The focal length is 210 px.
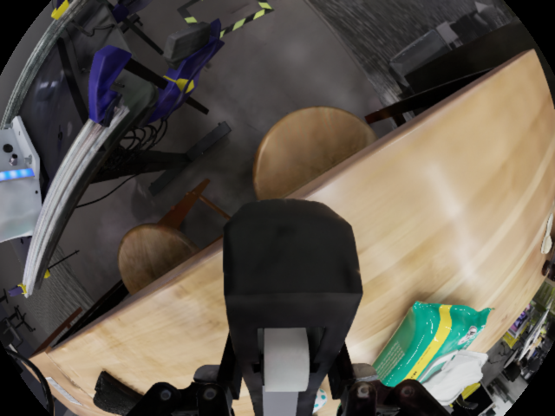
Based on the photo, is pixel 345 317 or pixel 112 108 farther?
pixel 112 108

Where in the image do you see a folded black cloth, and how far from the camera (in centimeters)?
(133,399), 20.9 centimeters

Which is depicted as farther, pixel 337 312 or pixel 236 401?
pixel 236 401

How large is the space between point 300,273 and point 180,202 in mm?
779

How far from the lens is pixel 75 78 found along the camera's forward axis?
0.17 m

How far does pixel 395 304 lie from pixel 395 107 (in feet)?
2.70

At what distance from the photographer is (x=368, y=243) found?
6.52 inches

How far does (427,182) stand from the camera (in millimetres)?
154

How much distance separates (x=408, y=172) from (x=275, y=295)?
0.508 feet

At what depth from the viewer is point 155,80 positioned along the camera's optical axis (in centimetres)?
19.4

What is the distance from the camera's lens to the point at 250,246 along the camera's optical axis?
0.246 ft

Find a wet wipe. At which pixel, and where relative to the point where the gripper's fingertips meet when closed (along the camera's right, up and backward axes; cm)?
[439, 380], offset (19.8, -14.2, -3.7)

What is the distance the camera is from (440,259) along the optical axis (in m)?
0.17

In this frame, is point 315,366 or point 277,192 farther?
point 277,192

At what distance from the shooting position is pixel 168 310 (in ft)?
0.59

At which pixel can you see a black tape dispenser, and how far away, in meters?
(303, 291), 0.060 meters

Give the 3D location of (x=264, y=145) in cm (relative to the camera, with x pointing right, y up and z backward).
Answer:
(-2.8, 13.9, -45.3)

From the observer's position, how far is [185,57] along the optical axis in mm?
209

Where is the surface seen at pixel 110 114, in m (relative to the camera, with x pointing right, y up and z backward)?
(-0.163, 0.091, -0.147)

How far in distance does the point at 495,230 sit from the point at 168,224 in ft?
2.45
